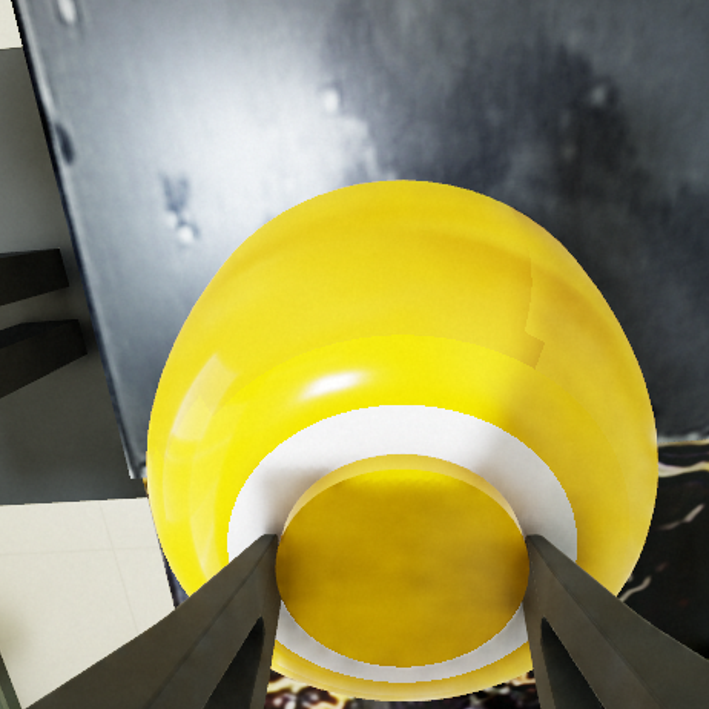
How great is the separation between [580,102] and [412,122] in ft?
0.153

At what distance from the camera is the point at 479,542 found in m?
0.095

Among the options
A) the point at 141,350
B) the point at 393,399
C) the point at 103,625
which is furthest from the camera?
the point at 103,625

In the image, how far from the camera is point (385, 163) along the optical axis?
15.3 centimetres

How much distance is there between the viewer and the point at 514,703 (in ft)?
0.677

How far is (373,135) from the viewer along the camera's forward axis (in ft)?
0.496

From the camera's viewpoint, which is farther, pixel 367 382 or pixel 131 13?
pixel 131 13

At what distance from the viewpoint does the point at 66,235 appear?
715mm

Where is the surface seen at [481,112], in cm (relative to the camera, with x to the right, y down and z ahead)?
(3.6, -6.7, 14.6)

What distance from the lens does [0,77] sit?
666 mm

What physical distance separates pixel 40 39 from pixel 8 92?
0.650 metres

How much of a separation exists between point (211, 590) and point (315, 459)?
0.090 ft

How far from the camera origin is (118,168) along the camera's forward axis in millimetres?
162

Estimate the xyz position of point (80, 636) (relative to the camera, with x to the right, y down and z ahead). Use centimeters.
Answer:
(-61.4, 64.1, 124.9)

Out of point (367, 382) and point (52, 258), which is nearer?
point (367, 382)

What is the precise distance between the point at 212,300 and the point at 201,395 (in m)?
0.024

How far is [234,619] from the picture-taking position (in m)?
0.078
